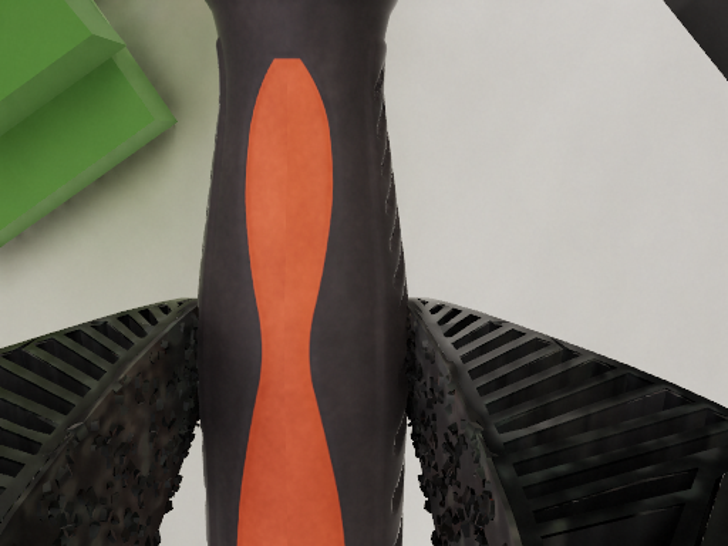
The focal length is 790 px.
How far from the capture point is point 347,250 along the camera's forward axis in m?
0.092

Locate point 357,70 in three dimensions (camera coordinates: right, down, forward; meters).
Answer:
(-0.001, -0.023, 0.091)

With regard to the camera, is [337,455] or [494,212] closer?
[337,455]

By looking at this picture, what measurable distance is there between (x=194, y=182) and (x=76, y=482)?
0.150 meters

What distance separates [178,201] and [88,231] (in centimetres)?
2.7

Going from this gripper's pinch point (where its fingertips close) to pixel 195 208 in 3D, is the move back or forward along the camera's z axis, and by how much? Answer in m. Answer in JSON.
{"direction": "forward", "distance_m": 0.101}

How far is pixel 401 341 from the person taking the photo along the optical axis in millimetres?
98

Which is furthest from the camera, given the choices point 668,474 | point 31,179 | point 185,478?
point 185,478

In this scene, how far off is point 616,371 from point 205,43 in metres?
0.159

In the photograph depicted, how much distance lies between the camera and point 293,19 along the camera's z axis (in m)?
0.087

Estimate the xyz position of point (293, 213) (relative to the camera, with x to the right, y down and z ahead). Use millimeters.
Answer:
(-8, -7, 90)

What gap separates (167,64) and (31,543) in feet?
0.547

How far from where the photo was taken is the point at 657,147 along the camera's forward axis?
203 millimetres

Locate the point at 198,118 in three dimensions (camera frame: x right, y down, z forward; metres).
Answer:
(-0.044, -0.041, 0.210)

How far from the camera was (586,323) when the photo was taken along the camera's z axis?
0.694 ft

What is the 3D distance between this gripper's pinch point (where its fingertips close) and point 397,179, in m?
0.103

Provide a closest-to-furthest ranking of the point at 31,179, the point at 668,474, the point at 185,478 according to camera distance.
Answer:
the point at 668,474 → the point at 31,179 → the point at 185,478

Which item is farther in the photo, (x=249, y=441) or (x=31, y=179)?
(x=31, y=179)

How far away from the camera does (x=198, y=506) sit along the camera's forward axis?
0.749 feet

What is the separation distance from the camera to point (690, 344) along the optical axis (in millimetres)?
210

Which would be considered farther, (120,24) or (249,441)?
(120,24)

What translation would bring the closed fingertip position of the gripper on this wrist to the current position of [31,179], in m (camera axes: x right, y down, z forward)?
(-0.075, -0.032, 0.085)

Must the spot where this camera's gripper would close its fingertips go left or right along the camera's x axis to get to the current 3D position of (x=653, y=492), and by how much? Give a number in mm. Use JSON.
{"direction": "right", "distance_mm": 31}

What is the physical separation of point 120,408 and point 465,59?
0.150 m

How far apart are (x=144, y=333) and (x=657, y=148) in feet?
0.507

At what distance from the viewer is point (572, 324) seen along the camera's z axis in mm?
212

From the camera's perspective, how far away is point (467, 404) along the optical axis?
7.4cm
